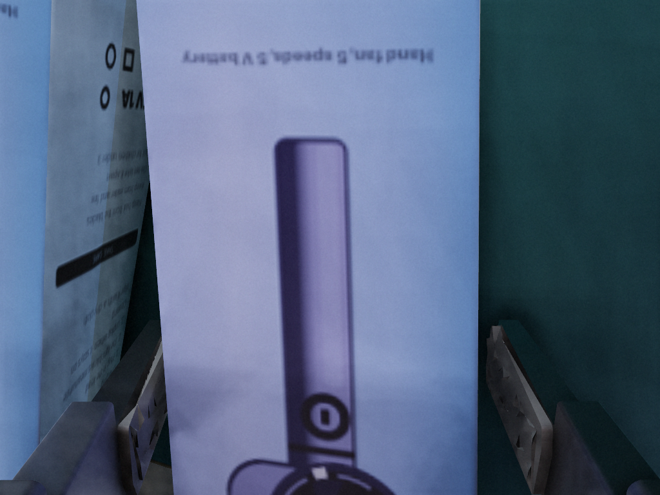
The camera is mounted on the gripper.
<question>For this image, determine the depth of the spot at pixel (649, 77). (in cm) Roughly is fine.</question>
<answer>The camera is 15 cm from the spot at pixel (649, 77).</answer>
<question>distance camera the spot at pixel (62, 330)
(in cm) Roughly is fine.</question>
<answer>Maybe 14 cm.</answer>
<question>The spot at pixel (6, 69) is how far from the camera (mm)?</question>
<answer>About 126 mm from the camera.</answer>
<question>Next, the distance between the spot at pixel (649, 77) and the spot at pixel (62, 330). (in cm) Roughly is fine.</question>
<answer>About 14 cm apart.</answer>
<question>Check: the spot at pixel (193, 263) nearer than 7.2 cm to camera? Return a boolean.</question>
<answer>false</answer>
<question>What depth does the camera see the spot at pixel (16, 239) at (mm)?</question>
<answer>Close to 132 mm.</answer>
